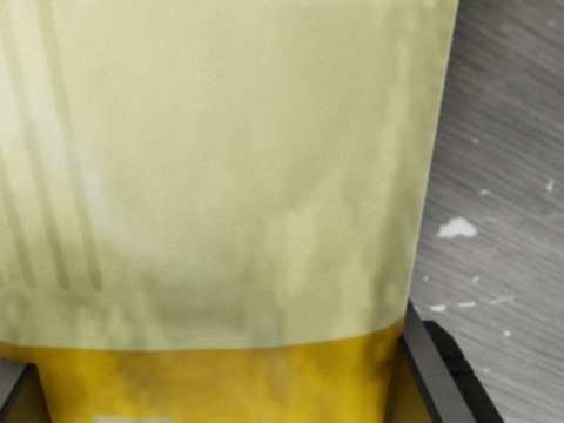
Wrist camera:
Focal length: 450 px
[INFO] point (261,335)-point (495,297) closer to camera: point (261,335)
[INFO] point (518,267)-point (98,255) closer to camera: point (98,255)
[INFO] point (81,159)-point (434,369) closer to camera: point (81,159)
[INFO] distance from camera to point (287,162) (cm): 6.4
